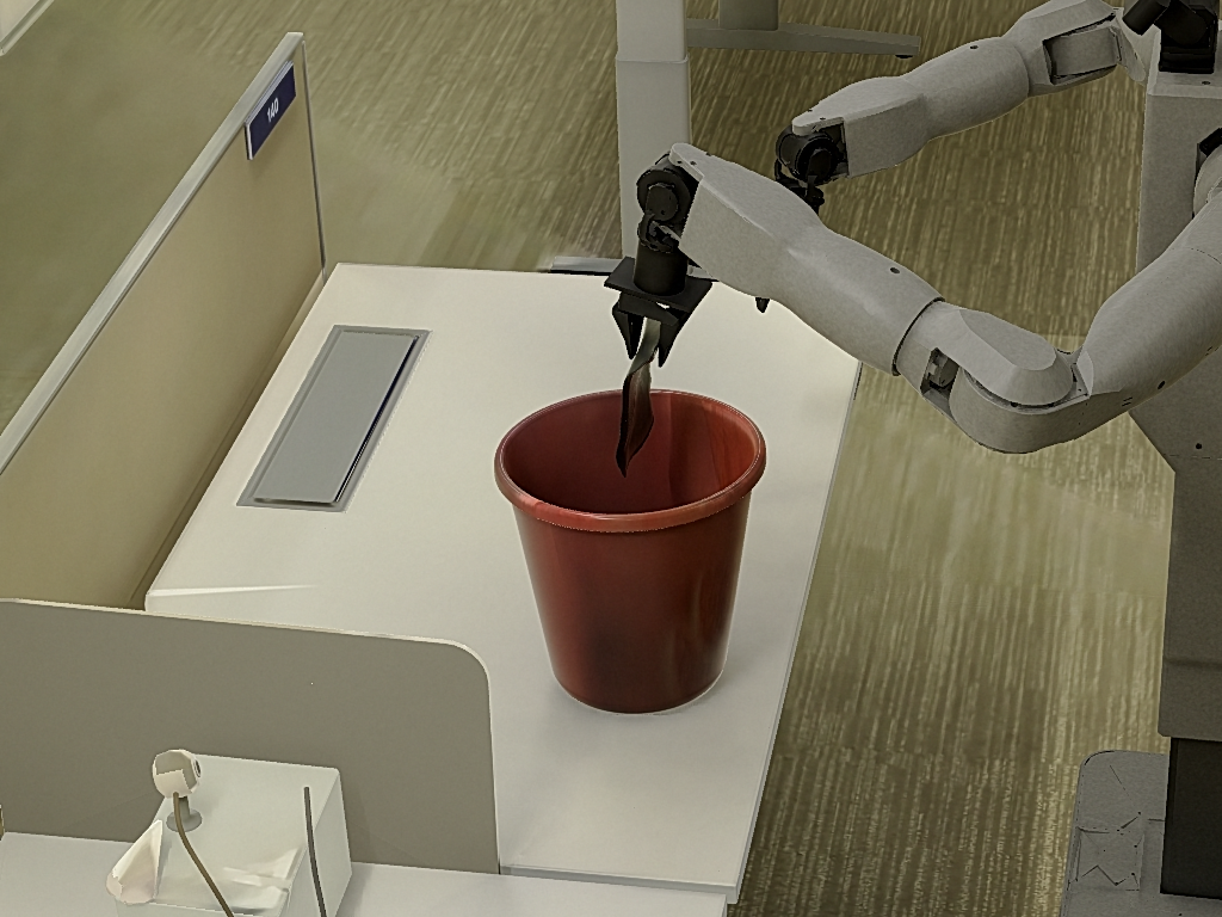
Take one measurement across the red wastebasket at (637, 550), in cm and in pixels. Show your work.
Physical size: about 25.7 cm
Edges: (516, 525), (739, 571)
Size in pixels = sqrt((739 - 516)^2 + (571 - 525)^2) = 228 px
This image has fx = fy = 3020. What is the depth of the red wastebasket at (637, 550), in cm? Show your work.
Depth = focal length * physical size / size in pixels = 3020 * 25.7 / 228 = 340.4 cm
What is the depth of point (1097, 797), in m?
4.13
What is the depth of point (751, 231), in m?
3.11
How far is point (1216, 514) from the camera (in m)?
3.62
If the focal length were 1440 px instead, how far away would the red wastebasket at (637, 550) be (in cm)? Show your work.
Depth = focal length * physical size / size in pixels = 1440 * 25.7 / 228 = 162.3 cm
